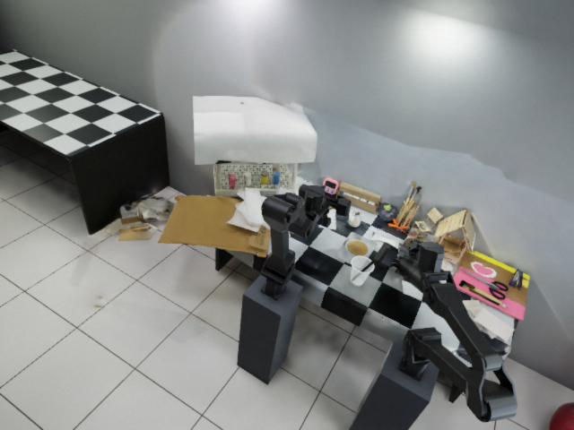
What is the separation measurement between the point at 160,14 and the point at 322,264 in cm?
128.1

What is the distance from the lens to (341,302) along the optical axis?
1264 mm

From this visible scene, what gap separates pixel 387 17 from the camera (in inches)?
49.31

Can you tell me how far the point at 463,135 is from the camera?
1320mm

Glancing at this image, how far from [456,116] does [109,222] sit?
1653 millimetres

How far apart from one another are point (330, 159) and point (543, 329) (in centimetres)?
107.5

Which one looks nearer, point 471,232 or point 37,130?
point 471,232

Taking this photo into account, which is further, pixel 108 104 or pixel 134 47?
pixel 108 104

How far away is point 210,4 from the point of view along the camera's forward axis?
154.9 cm

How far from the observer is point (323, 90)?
149.5 centimetres

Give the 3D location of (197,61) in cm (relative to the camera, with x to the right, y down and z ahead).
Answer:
(-39.3, -67.7, 172.6)

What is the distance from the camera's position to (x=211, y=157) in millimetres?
1398

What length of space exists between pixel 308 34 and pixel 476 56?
1.869ft

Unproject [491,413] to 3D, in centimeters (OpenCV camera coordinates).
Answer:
(39.6, 38.6, 76.2)

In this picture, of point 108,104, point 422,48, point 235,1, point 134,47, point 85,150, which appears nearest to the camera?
point 422,48

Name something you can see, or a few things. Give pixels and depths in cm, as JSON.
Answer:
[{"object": "painted cardboard board", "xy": [500, 270], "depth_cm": 144.0}, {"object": "large brown cardboard sheet", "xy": [188, 224], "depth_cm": 144.0}, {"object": "large white sheet", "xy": [240, 116], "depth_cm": 149.7}, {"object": "wooden stick house", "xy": [448, 240], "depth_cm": 152.6}]

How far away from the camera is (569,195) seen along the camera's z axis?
1250mm

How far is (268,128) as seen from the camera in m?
1.452
